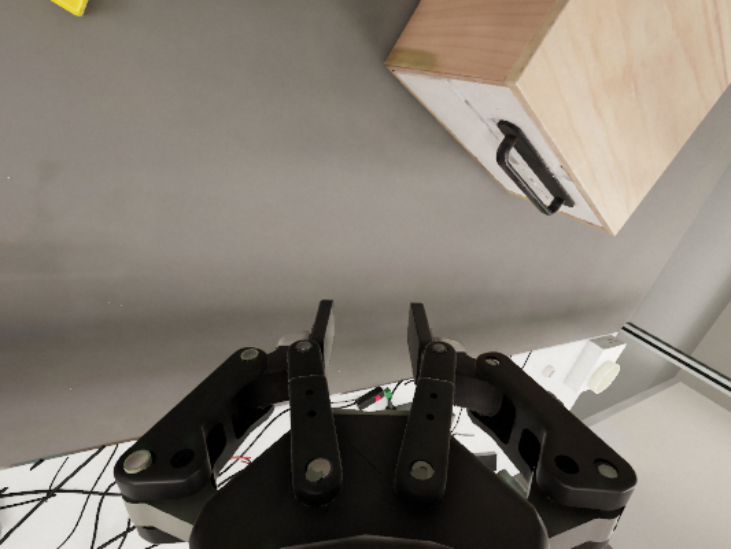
<question>Guess how far pixel (x=269, y=497) is from the lens. Answer in a sentence.</question>
<answer>Pixel (x=269, y=497) is at a depth of 93mm.</answer>
<question>Guess how far pixel (x=244, y=180) is from the lens. Answer in a sentence.</question>
<answer>Pixel (x=244, y=180) is at a depth of 448mm.</answer>
<question>Guess how far pixel (x=225, y=327) is from the lens. Answer in a sentence.</question>
<answer>Pixel (x=225, y=327) is at a depth of 530mm.</answer>
<question>Guess how far pixel (x=344, y=95) is from the lens. Answer in a sentence.</question>
<answer>Pixel (x=344, y=95) is at a depth of 461mm.</answer>
<question>Guess how far pixel (x=335, y=140) is from the lens. Answer in a sentence.</question>
<answer>Pixel (x=335, y=140) is at a depth of 482mm.</answer>
<question>Guess how far pixel (x=162, y=522) is from the lens. Answer in a sentence.</question>
<answer>Pixel (x=162, y=522) is at a depth of 98mm.</answer>
